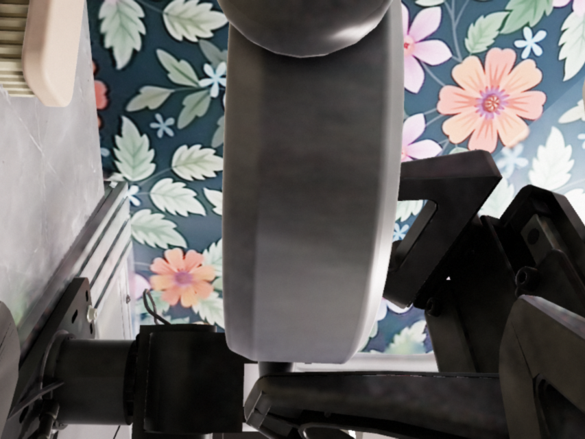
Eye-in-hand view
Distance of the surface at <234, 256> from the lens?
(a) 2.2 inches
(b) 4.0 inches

b

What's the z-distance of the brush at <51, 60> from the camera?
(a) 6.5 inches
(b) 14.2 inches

b

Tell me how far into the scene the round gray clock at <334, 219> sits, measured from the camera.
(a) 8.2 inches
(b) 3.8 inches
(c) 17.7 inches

b

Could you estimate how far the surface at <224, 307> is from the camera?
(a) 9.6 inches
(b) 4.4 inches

b

